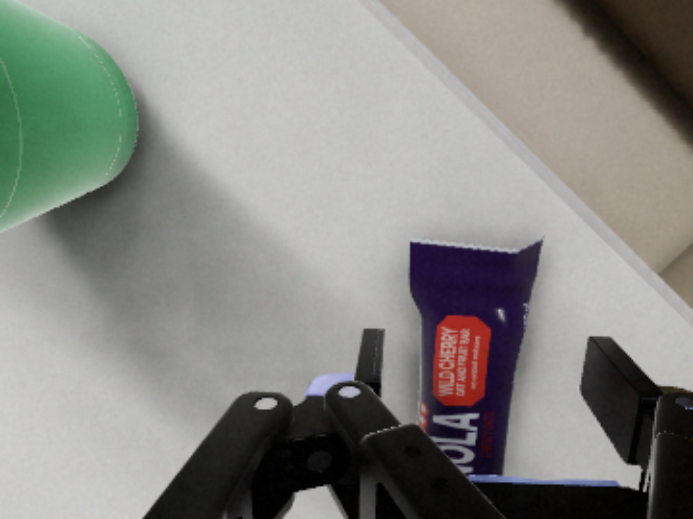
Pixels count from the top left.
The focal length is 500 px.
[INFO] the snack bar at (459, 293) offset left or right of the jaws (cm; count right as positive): -0.6
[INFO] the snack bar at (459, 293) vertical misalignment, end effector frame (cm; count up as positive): 1.5
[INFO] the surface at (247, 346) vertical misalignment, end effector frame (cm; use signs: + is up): -1.3
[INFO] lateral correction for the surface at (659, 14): right
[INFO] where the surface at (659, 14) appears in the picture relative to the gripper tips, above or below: above
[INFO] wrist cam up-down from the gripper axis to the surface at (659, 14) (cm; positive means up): 12.7
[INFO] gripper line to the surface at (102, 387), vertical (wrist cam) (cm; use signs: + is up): -3.2
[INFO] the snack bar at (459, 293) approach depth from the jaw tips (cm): 1.5
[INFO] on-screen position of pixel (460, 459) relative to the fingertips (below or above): below
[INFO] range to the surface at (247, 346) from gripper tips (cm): 9.4
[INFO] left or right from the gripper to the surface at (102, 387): left
